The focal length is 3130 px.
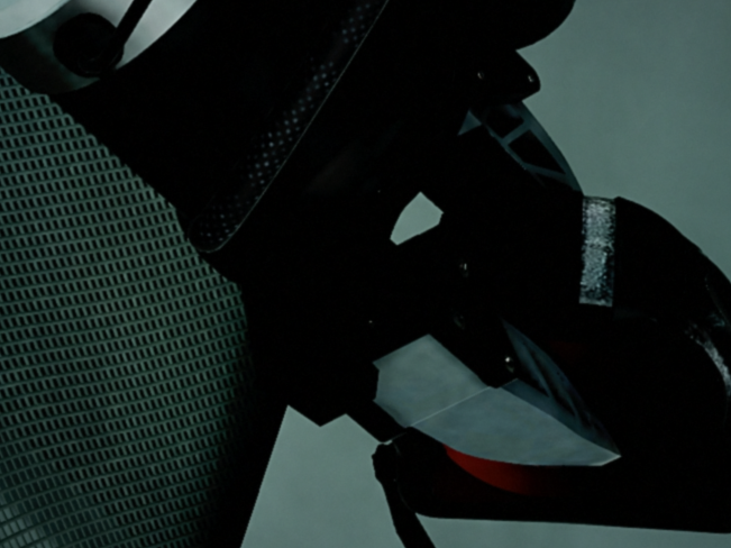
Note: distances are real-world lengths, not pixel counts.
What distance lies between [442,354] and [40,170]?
33.5 centimetres

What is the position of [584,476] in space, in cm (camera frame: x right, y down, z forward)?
(5.3, 4.9, 75.6)

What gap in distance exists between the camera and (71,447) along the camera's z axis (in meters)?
0.94

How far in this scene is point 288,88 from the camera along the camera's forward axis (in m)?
0.61

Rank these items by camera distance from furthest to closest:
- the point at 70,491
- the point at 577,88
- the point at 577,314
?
1. the point at 577,88
2. the point at 70,491
3. the point at 577,314

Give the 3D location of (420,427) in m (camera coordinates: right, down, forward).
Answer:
(0.012, 0.035, 0.707)

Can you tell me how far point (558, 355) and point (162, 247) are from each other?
322 mm

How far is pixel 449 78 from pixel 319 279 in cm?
5.2

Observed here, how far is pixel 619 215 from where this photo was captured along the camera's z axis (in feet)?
2.41

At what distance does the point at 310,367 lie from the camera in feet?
2.15

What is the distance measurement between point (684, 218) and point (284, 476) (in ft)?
0.50

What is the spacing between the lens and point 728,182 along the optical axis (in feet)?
3.32

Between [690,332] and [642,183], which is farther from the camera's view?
[642,183]

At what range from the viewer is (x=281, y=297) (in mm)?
685

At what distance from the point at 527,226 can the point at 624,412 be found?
0.165ft

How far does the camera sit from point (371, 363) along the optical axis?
663 millimetres

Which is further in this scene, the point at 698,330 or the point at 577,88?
the point at 577,88

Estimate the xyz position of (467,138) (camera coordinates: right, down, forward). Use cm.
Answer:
(2.4, -3.2, 74.0)

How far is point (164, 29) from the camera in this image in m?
0.64

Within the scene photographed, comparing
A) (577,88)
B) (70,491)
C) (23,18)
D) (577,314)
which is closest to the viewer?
(23,18)

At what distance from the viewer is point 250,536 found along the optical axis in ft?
3.19

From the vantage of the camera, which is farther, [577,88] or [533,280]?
[577,88]
